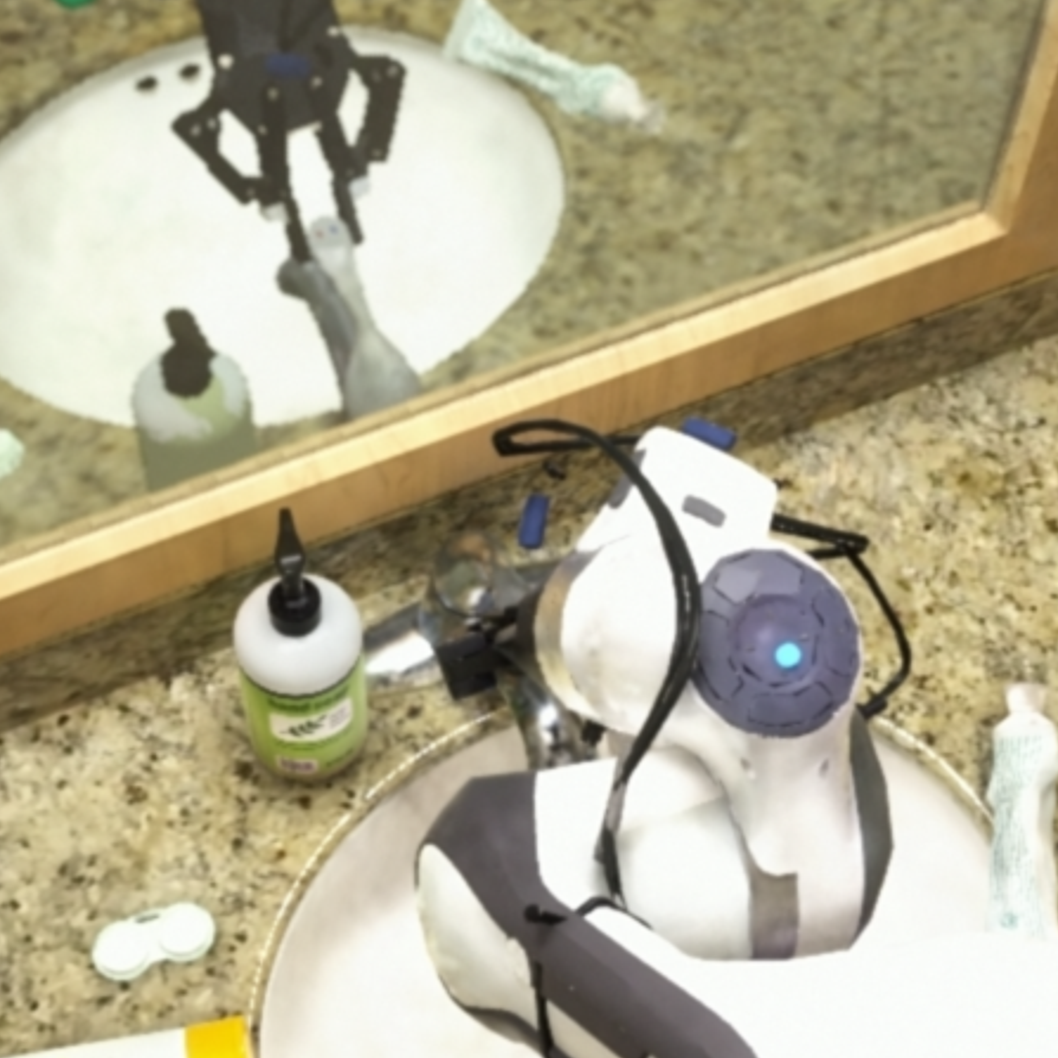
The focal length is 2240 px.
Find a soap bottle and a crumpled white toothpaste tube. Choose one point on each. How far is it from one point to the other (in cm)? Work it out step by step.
Soap bottle: pixel (323, 718), depth ≈ 118.8 cm
Crumpled white toothpaste tube: pixel (1014, 910), depth ≈ 119.1 cm
Offset across the image ≈ 38.0 cm
Depth offset = 119.1 − 118.8 = 0.3 cm
Total distance = √(offset across the image² + depth offset²) = √(38.0² + 0.3²) = 38.0 cm
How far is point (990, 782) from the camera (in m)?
1.245
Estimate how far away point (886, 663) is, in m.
1.301
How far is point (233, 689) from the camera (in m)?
1.279
